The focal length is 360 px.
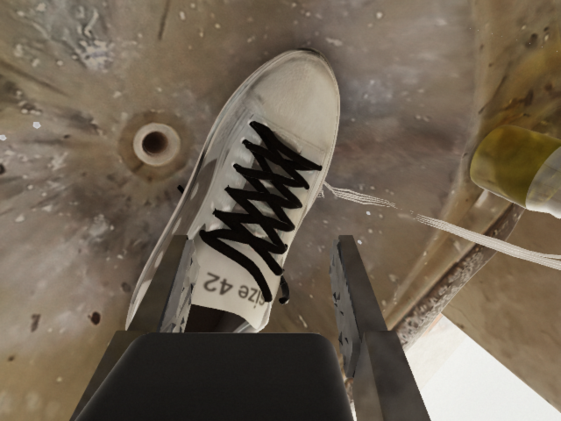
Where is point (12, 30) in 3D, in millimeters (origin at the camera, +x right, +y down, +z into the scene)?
(-161, -108, 218)

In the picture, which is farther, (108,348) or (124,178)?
(124,178)

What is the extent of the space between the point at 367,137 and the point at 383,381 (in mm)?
299

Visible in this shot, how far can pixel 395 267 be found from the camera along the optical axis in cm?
35.5

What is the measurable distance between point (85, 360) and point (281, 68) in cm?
28.9

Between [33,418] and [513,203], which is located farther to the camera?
[513,203]

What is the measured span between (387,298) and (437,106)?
7.20 inches

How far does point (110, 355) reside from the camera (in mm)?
76

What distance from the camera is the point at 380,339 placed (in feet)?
0.260

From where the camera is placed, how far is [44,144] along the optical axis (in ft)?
0.903

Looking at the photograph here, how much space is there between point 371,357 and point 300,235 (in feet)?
1.027

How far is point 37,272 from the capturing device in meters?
0.292

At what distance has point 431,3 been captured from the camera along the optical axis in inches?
9.51

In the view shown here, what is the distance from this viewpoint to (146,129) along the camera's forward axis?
327mm

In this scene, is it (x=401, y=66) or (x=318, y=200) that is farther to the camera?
(x=318, y=200)

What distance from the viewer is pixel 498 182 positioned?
0.962 ft

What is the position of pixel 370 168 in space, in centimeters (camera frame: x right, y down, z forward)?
(8.9, -4.1, 35.7)

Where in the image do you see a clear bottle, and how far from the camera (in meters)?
[519,167], 0.276 meters
